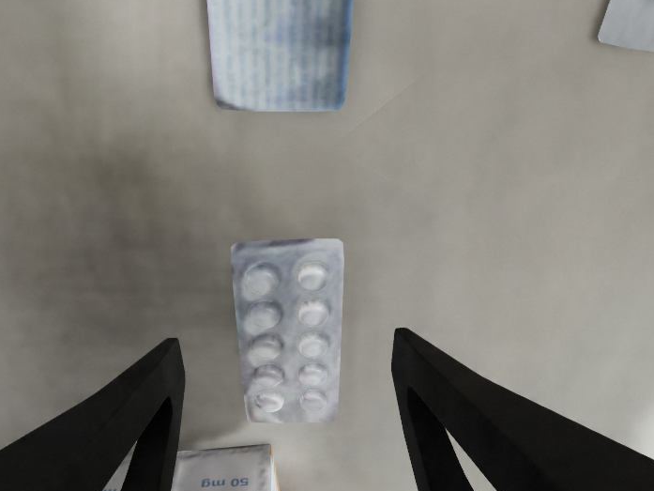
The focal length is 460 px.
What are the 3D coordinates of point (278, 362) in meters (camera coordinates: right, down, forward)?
(-0.018, 0.042, 0.159)

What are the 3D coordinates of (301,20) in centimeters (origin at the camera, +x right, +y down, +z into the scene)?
(-0.7, -5.2, 10.8)

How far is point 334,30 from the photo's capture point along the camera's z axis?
0.358 ft

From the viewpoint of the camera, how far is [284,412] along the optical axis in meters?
0.172

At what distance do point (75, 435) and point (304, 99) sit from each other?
3.53 inches

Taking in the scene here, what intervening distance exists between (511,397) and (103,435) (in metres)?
0.065

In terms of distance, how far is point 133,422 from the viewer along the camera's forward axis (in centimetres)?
7.8

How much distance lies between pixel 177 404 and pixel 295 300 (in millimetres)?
52

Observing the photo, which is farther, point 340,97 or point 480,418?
point 340,97

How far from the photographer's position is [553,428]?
67 millimetres

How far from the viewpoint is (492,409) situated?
0.237 ft

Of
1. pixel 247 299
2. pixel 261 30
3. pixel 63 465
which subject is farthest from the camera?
pixel 247 299

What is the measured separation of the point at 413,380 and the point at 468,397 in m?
0.026

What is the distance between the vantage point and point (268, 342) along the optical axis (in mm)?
151

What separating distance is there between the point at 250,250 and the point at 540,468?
9.8 centimetres

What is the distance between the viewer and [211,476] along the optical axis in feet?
0.546

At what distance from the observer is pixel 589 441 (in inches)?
2.50

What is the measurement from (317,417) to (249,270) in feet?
0.230

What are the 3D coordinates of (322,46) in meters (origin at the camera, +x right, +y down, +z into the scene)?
(-0.002, -0.047, 0.111)

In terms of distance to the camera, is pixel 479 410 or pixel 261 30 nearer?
pixel 479 410

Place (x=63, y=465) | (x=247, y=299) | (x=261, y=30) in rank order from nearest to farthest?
(x=63, y=465)
(x=261, y=30)
(x=247, y=299)

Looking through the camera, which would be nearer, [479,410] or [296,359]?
[479,410]

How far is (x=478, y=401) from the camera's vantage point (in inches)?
2.96
